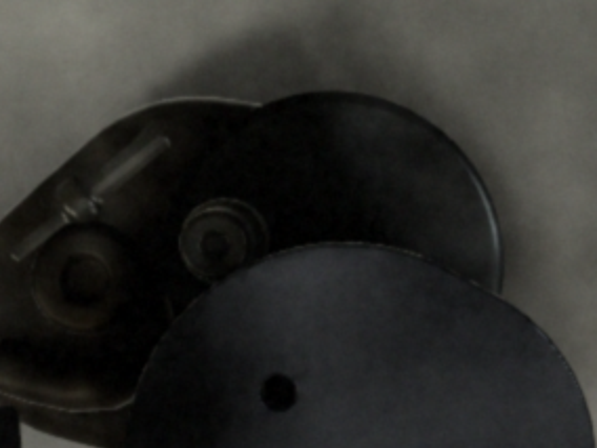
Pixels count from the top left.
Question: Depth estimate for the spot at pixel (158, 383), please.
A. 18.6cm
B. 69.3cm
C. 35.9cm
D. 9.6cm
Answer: D

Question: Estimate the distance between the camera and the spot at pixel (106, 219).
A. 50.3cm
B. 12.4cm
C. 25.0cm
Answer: B

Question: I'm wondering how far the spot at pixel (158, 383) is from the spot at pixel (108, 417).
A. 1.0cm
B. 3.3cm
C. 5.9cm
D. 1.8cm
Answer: B

